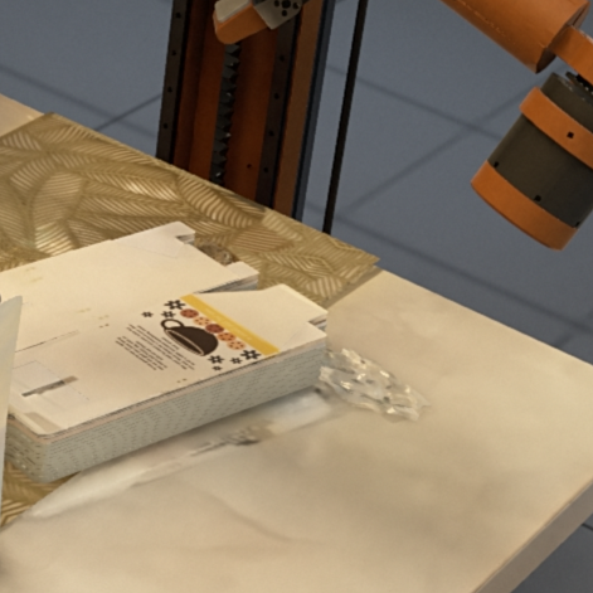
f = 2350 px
Operator: Where along the depth axis is the flat white box at (147, 304), counting from the camera?
1) 0.4 m
2) 3.6 m
3) 0.8 m
4) 1.7 m
Robot: 4
Operator: Please tell me the depth of the clear plastic wrap at (370, 375) as seen from the camera.
1) 2.9 m
2) 1.7 m
Robot: 2
Operator: What's the camera's distance to point (348, 168)?
1) 1.8 m
2) 0.5 m
3) 3.5 m
4) 0.9 m
Robot: 3
Operator: Determine the distance from point (329, 316) to the clear plastic wrap at (370, 375). No need to be exact.
Robot: 0.1 m
Operator: Depth estimate for point (329, 316), please.
1) 3.9 m
2) 2.7 m
3) 1.8 m
4) 1.2 m
Robot: 3
Operator: distance camera point (32, 83)
1) 3.6 m
2) 2.0 m
Robot: 1
Operator: In terms of depth, which comes first from the camera: point (113, 76) or point (292, 515)?
1) point (292, 515)
2) point (113, 76)
Robot: 1
